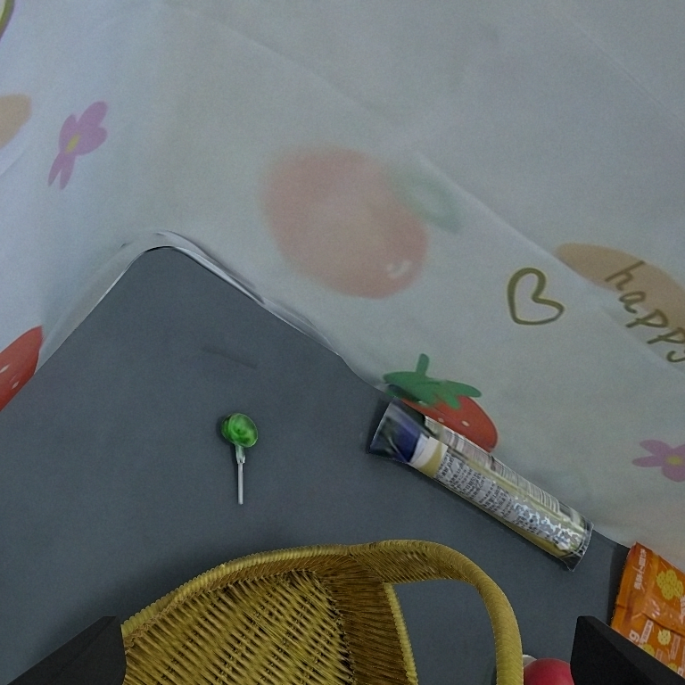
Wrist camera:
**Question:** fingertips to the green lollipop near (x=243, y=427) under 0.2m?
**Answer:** No.

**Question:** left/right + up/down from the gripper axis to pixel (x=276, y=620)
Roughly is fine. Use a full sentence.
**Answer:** The alignment correction needed for pixel (x=276, y=620) in gripper coordinates is 0.06m to the left and 0.27m down.

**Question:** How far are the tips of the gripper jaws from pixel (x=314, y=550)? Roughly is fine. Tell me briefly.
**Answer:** Straight-line range from the fingertips to pixel (x=314, y=550): 0.32m.

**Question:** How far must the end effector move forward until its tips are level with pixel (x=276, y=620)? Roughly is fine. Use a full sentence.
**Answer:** To be level with pixel (x=276, y=620), the gripper must still advance 0.28m.

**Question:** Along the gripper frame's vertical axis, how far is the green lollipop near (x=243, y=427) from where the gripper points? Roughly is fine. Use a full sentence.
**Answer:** The up/down move of the end effector in its own frame that lines it up with the green lollipop near (x=243, y=427) is 0.13m down.

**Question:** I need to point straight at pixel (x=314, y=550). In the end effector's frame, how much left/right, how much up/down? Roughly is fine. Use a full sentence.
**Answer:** Aligning the claw with pixel (x=314, y=550) in the gripper's frame takes 0.02m to the left and 0.19m down.

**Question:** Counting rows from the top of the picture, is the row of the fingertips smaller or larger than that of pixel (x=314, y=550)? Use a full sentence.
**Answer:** The row number is larger for the fingertips.

